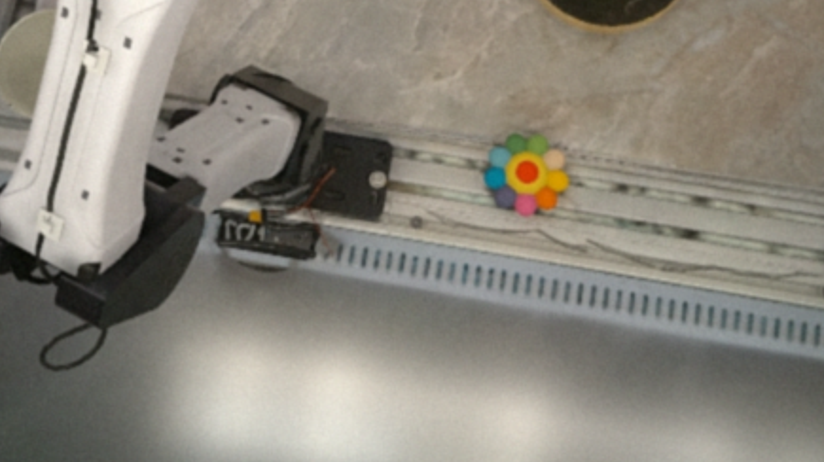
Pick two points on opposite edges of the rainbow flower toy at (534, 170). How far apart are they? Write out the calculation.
Actual size: about 7.0 cm
Edge pixels: (487, 185), (564, 161)
Size in the image = sqrt((564 - 487)^2 + (185 - 161)^2) = 81 px
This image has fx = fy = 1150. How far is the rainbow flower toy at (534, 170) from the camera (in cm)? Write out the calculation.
Depth = focal length * actual size / size in the image = 1150 * 7.0 / 81 = 99.4 cm
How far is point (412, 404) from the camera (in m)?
0.97
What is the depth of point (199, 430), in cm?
97.1
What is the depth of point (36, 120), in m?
0.55
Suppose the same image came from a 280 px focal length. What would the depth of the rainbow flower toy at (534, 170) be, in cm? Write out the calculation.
Depth = focal length * actual size / size in the image = 280 * 7.0 / 81 = 24.2 cm
